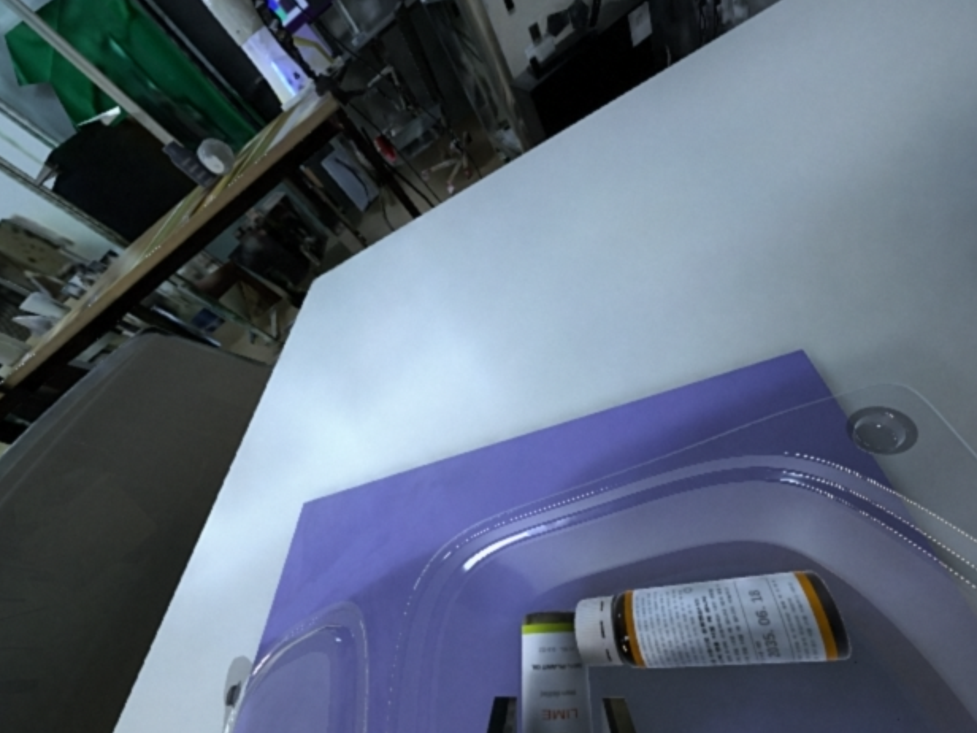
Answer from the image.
- Say whether the arm needs to shift left or right to align with pixel column 673, row 132.
- Right
- How much do the fingers need to go left or right to get in line with pixel column 741, row 216? In meters, please.
- Right 0.116 metres
- What's the remaining forward stroke to pixel column 673, row 132? In meters, please.
- 0.151 metres
- How far above or below the gripper's pointing line does pixel column 673, row 132 sit in the in-hand camera? In meters, please.
- Up 0.355 metres
- In the picture from the camera on the wrist, what's the up/down difference between pixel column 741, row 216 and the gripper's direction line? In meters, please.
- Up 0.235 metres
- Estimate how much forward motion is left before the fingertips draw even with pixel column 741, row 216. In meters, please.
- 0.083 metres
